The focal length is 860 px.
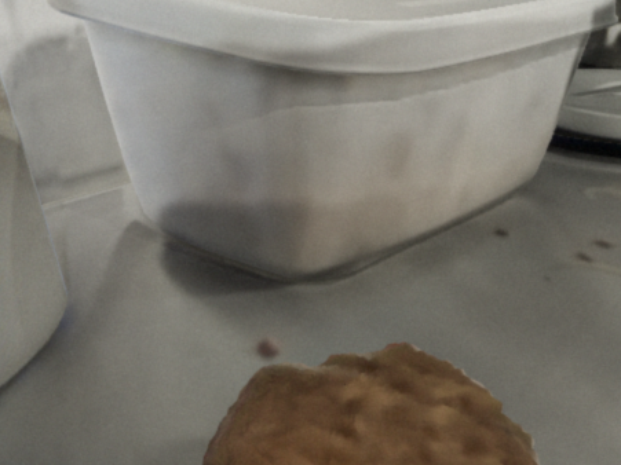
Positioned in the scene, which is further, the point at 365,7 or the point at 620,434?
the point at 365,7

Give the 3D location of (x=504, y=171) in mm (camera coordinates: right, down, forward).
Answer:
(101, -32, 446)

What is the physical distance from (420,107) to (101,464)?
18.5cm

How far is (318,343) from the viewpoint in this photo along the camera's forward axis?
0.324 meters

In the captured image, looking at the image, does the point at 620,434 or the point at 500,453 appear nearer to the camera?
the point at 500,453

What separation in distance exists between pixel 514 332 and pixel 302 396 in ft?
0.579

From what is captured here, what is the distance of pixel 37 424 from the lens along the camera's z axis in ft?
0.884

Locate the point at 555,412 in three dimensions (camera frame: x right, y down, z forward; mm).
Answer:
(82, 60, 283)

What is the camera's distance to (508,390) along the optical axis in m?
0.296

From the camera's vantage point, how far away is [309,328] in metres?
0.335

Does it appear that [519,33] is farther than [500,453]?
Yes

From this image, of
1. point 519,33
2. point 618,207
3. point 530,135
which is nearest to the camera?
point 519,33

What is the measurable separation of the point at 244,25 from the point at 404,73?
5.8 cm

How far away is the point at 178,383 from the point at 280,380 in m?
0.117

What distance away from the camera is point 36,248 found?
31.4 cm

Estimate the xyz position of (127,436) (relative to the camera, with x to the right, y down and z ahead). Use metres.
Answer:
(-0.057, 0.063, 0.264)

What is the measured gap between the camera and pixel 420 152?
36.5 cm

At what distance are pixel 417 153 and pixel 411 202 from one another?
0.087 feet

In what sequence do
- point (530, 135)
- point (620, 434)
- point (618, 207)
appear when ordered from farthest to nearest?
point (618, 207), point (530, 135), point (620, 434)

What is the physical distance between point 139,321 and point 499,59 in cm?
19.1

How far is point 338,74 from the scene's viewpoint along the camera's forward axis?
12.32 inches

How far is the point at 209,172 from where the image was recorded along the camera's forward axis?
35.6cm

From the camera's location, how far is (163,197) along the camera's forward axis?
386 mm
